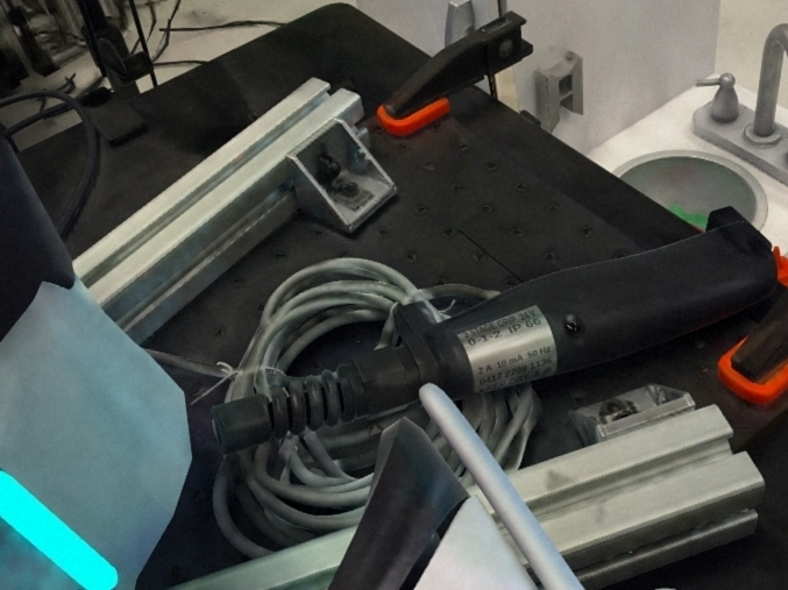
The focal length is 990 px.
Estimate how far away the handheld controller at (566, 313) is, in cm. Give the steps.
Actual span ≈ 25.7 cm
Opposite edges: (210, 423), (772, 251)
Apparent span = √((772 - 210)² + (423 - 251)²) = 588 px
Distance = focal length · actual span / apparent span = 990 · 25.7 / 588 = 43.3 cm
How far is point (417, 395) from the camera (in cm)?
40.5
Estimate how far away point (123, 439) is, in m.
0.34
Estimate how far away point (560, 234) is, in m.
0.51
